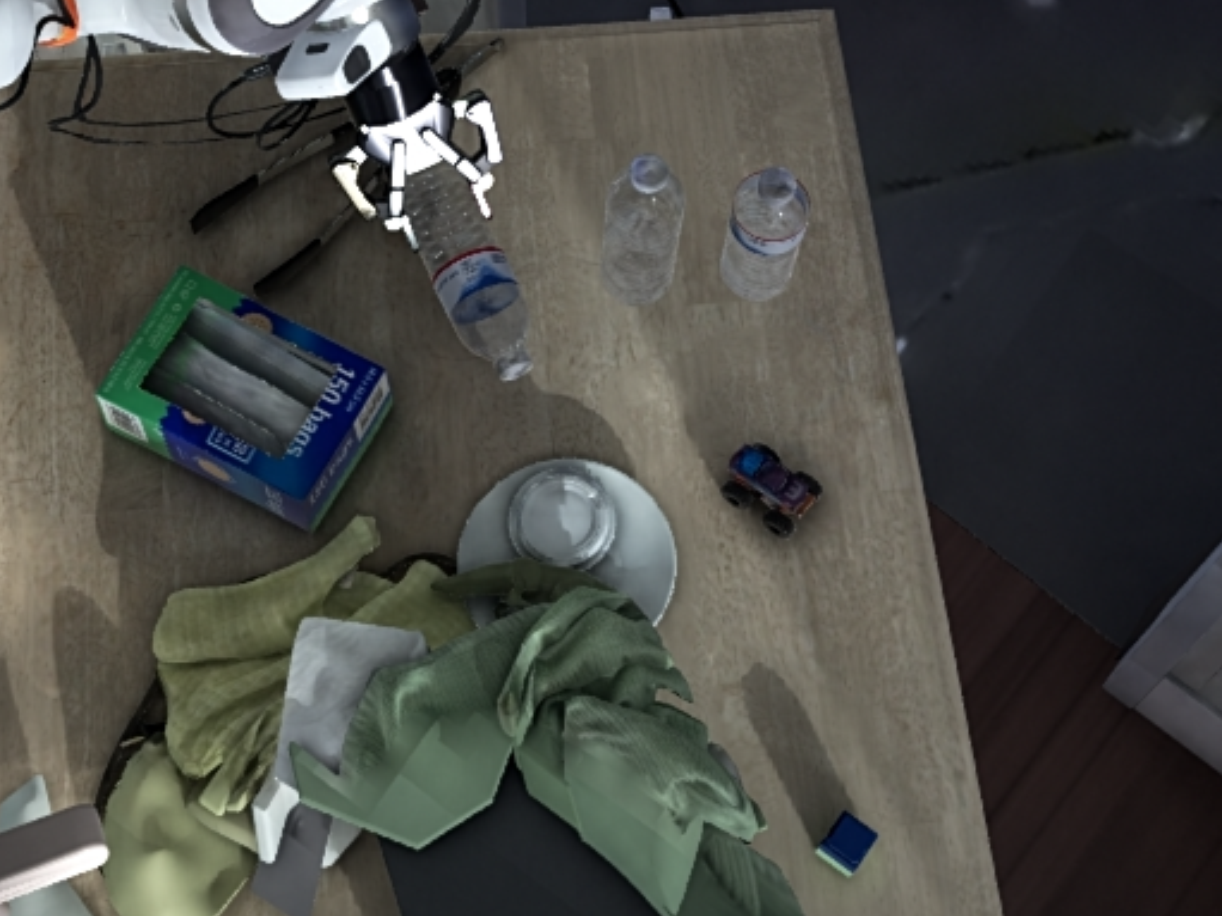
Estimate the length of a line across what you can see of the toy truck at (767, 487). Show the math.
Real span: about 7.2 cm
Opposite edges: (729, 462), (803, 512)
Span in pixels = sqrt((803 - 729)^2 + (512 - 462)^2) = 89 px
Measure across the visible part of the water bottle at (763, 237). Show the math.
Real span: about 6.1 cm
Opposite edges: (727, 227), (798, 247)
Span in pixels = sqrt((798 - 727)^2 + (247 - 227)^2) = 74 px
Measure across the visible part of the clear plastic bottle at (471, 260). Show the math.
Real span: about 6.1 cm
Opposite edges: (431, 279), (499, 248)
Span in pixels = sqrt((499 - 431)^2 + (279 - 248)^2) = 75 px
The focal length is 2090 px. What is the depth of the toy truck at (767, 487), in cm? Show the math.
Depth = focal length * real span / span in pixels = 2090 * 7.2 / 89 = 169.1 cm
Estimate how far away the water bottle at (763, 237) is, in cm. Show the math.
Depth = focal length * real span / span in pixels = 2090 * 6.1 / 74 = 172.3 cm
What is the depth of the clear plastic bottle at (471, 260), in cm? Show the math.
Depth = focal length * real span / span in pixels = 2090 * 6.1 / 75 = 170.0 cm
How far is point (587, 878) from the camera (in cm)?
139.9
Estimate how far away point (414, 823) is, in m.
1.393
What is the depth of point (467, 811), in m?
1.395
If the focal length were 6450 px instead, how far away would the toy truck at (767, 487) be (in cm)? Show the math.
Depth = focal length * real span / span in pixels = 6450 * 7.2 / 89 = 521.8 cm
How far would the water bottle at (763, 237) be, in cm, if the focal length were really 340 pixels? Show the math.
Depth = focal length * real span / span in pixels = 340 * 6.1 / 74 = 28.0 cm
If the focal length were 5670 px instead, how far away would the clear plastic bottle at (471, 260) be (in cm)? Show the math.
Depth = focal length * real span / span in pixels = 5670 * 6.1 / 75 = 461.2 cm
